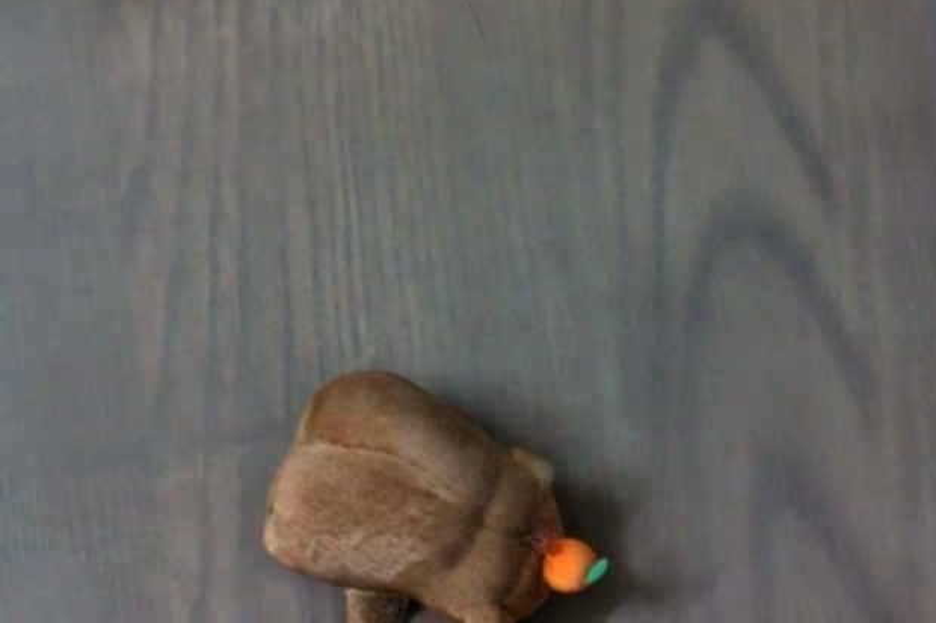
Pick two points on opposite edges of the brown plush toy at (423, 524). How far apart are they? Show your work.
Real span ≈ 11.4 cm
Opposite edges: (288, 451), (549, 593)
Span in pixels = sqrt((549 - 288)^2 + (593 - 451)^2) = 297 px
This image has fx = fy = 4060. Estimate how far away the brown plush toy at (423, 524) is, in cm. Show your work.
Distance from the camera = focal length * real span / span in pixels = 4060 * 11.4 / 297 = 155.8 cm
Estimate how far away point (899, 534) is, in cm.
159.1
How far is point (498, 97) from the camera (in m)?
1.632
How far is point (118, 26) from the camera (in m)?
1.634
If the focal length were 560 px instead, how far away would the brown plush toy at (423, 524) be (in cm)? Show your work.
Distance from the camera = focal length * real span / span in pixels = 560 * 11.4 / 297 = 21.5 cm
